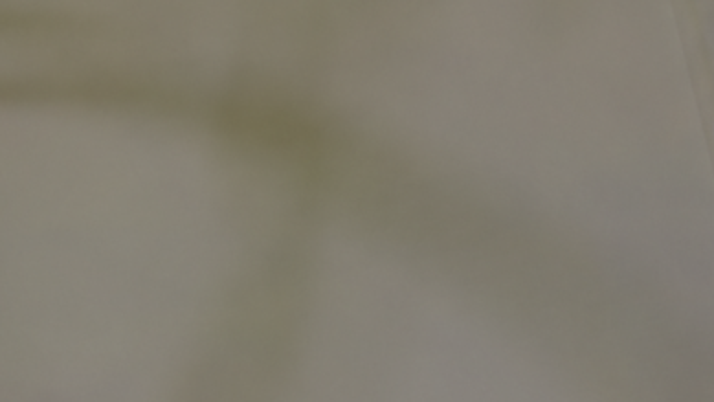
Operator: What distance separates pixel [329, 79] from the camera?
Robot: The distance between the camera and pixel [329, 79] comes out to 10.8 in.
Operator: i need the depth for pixel [61, 281]
Robot: Pixel [61, 281] appears at a camera distance of 9.6 in.
Operator: What distance is there between pixel [665, 169] and pixel [533, 72]?
Robot: distance from pixel [665, 169] to pixel [533, 72] is roughly 1.3 in
Operator: i need the depth for pixel [665, 169]
Robot: From where the picture was taken, pixel [665, 169] is about 10.2 in away.
Operator: Next, the distance between pixel [61, 281] and pixel [573, 219].
Robot: In the real scene, pixel [61, 281] and pixel [573, 219] are separated by 3.6 in, point to point.
